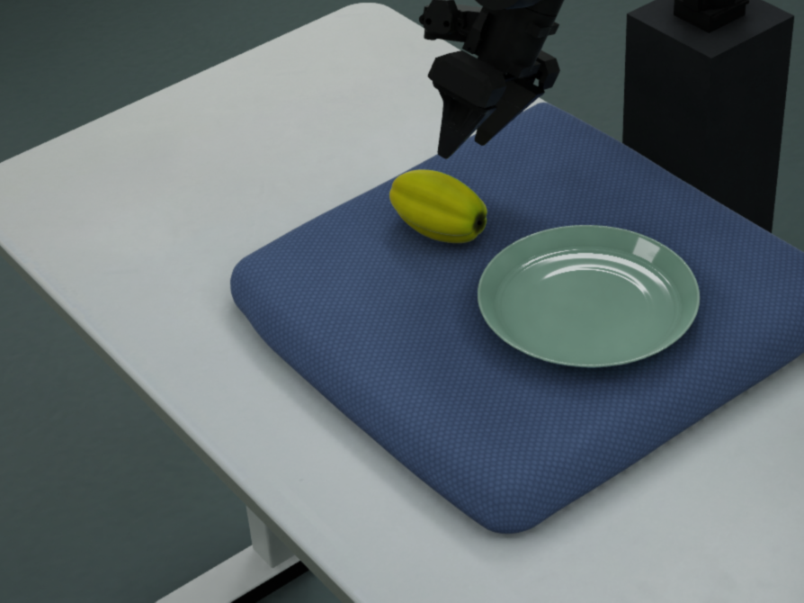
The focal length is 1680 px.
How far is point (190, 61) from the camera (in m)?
3.439
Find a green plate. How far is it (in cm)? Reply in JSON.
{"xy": [608, 287], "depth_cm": 155.7}
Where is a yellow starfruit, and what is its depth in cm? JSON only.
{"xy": [459, 219], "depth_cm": 159.2}
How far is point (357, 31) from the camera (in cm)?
205.5
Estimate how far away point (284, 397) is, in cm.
155.4
